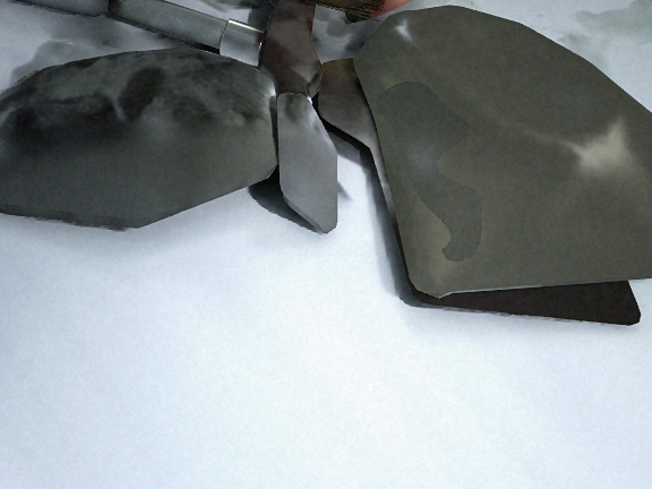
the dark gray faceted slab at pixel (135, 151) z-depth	0.804 m
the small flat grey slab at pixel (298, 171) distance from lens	0.817 m
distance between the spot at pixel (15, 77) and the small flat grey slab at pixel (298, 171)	0.157 m
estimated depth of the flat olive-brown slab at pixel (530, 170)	0.835 m
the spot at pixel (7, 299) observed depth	0.761 m
